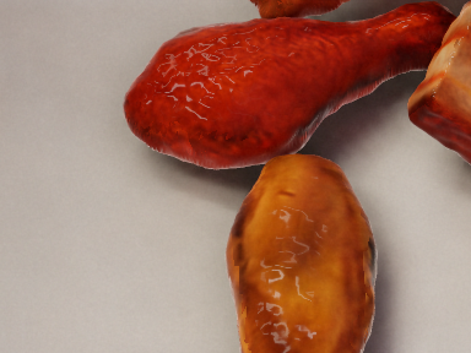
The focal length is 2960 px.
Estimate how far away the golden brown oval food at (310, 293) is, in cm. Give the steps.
Physical size ≈ 3.2 cm
Edge pixels: (230, 293), (374, 293)
Size in the image = 374 − 230 = 144 px
Distance from the camera = focal length × physical size ÷ size in the image = 2960 × 3.2 ÷ 144 = 65.8 cm
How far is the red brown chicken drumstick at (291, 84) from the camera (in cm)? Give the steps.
Physical size ≈ 3.1 cm
Edge pixels: (285, 17), (298, 150)
Size in the image = √((298 − 285)² + (150 − 17)²) = 134 px
Distance from the camera = focal length × physical size ÷ size in the image = 2960 × 3.1 ÷ 134 = 68.5 cm
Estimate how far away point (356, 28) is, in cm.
68.6
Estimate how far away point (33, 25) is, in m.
0.706
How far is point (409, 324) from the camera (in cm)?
66.4
